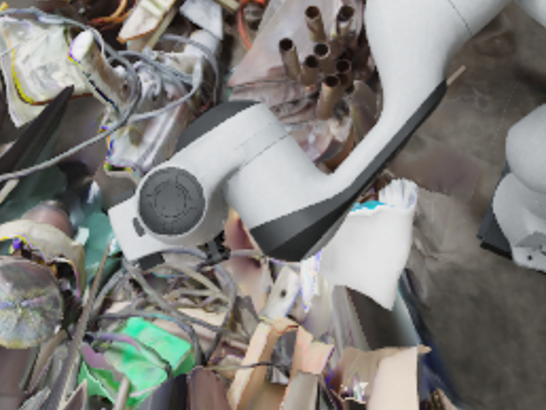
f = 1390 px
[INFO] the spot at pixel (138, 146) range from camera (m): 2.0
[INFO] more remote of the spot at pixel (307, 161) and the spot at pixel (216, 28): spot at pixel (216, 28)
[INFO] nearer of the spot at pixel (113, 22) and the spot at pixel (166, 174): spot at pixel (166, 174)
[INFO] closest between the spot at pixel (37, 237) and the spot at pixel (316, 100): spot at pixel (37, 237)
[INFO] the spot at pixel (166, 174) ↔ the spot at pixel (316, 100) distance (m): 0.8
